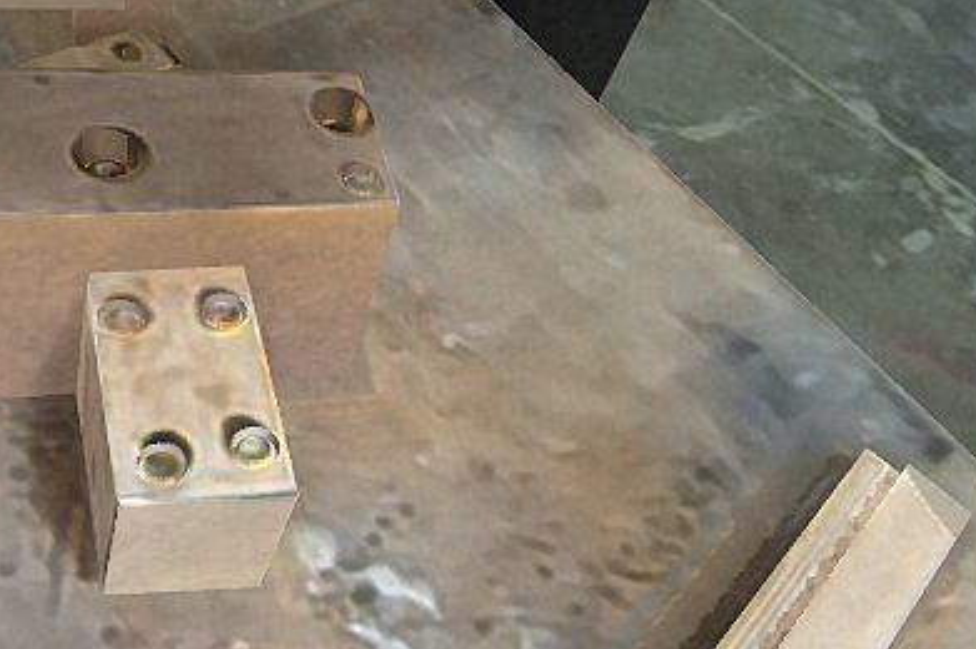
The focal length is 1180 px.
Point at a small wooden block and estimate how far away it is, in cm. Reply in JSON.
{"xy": [183, 463], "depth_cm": 31.2}
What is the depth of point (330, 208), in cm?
33.3
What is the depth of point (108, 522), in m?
0.317
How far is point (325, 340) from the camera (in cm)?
38.7
